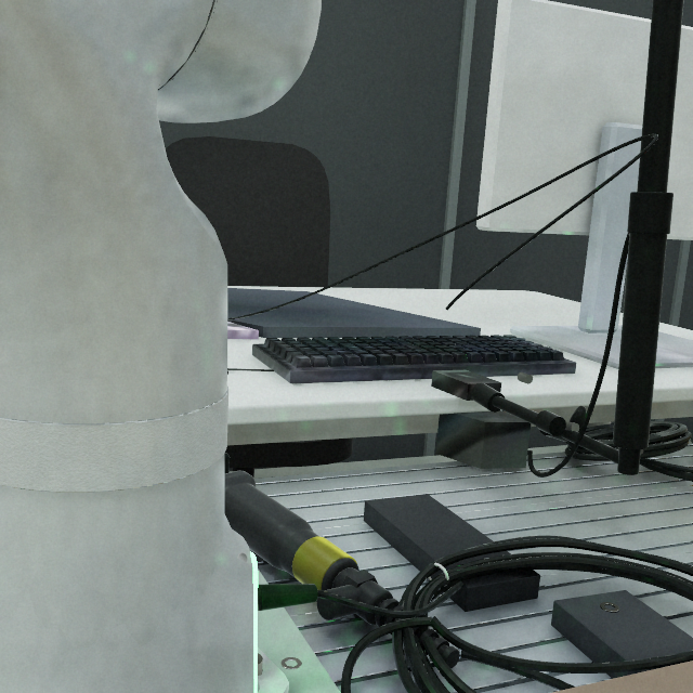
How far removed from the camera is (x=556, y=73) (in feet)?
3.711

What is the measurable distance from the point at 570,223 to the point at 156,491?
99.0 cm

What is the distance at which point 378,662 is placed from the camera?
1.586 ft

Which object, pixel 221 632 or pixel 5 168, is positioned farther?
pixel 221 632

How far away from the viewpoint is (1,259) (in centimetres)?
27.4

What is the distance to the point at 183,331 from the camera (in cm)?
31.0

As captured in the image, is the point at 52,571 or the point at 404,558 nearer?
the point at 52,571

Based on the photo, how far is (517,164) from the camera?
1.137 m

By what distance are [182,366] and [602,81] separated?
3.361 feet

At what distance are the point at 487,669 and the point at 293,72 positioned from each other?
349 millimetres

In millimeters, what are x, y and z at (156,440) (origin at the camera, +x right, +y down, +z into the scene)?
(-71, 35, 309)

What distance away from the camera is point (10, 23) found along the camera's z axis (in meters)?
0.225

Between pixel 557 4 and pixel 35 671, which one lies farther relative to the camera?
pixel 557 4

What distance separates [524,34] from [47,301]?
0.972 m

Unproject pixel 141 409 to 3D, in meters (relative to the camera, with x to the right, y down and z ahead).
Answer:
(-0.076, 0.023, 0.305)

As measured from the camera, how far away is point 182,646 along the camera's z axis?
1.096 feet

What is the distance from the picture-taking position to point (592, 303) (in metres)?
1.197
